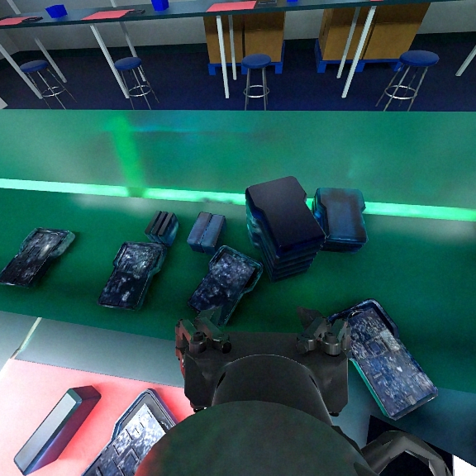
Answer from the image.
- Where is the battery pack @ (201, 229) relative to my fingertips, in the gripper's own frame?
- 11.9 cm left, then 10.7 cm up, then 18.5 cm forward.
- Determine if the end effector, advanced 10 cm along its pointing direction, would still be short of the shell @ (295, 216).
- No.
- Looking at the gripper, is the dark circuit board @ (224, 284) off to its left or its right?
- Left.
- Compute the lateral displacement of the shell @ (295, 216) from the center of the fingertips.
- 6.1 cm right.
